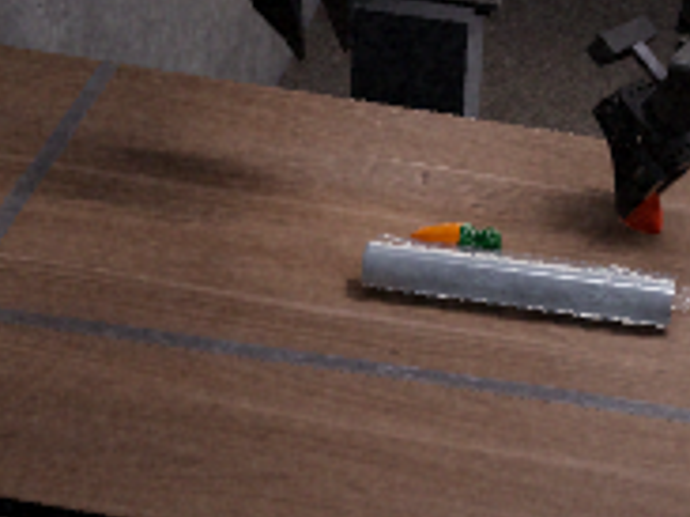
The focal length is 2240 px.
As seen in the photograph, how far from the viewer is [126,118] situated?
8.090 ft

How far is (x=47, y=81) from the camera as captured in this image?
252.7 centimetres

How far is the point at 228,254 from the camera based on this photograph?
7.407ft

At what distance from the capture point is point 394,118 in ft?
8.13

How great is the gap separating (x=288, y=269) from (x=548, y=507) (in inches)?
16.77

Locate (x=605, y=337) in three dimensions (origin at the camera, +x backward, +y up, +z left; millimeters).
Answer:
(-2153, -76, -251)

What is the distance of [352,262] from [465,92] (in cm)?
53.8

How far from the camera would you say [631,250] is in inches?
89.63

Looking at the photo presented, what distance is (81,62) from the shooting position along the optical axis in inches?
100.91

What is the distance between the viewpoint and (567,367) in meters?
2.11

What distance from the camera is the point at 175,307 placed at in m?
2.18

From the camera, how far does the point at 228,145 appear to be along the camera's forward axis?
2426 mm

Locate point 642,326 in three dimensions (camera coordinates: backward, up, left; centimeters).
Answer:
(-217.0, -6.6, -29.0)

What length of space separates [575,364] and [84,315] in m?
0.47

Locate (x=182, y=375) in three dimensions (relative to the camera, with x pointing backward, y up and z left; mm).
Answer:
(-2095, -108, 149)
